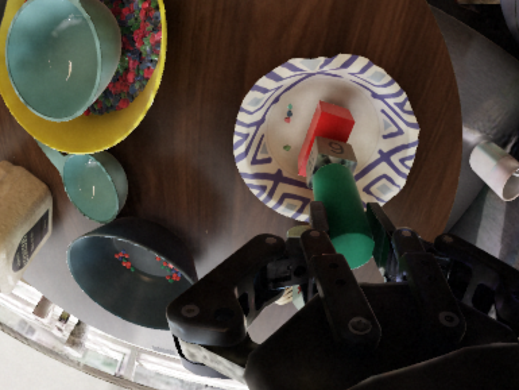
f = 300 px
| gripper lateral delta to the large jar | 33.7 centimeters to the left. |
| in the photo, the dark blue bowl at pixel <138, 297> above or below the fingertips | Below. |
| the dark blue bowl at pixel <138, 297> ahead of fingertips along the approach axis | 13.3 centimeters. |
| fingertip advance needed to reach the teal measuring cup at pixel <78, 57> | 5.4 centimeters. |
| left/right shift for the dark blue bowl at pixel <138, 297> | 24.0 centimeters to the left. |
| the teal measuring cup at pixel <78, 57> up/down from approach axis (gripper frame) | 10.9 centimeters up. |
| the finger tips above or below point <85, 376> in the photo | Above. |
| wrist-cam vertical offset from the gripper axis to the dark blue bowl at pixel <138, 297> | 18.9 centimeters down. |
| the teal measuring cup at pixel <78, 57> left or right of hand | Left. |
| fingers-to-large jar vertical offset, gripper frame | 3.8 centimeters down. |
